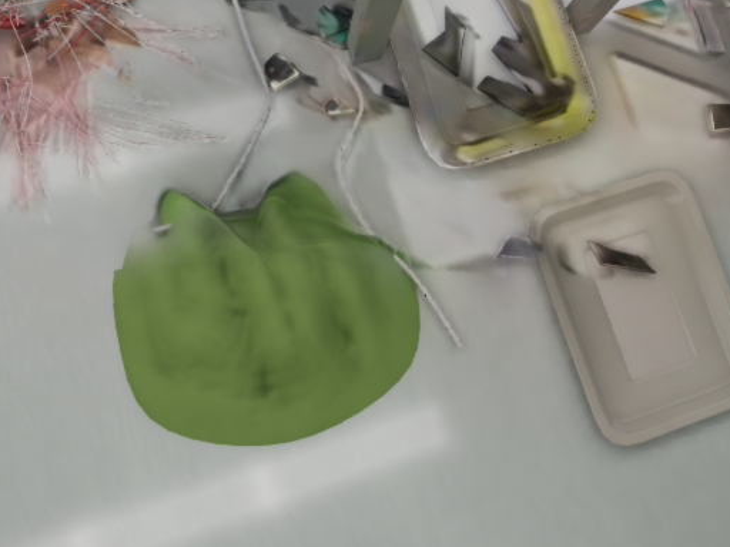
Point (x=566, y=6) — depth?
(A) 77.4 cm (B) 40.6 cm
A
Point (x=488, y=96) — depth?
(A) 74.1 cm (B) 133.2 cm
A
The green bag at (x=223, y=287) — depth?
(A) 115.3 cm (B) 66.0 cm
B
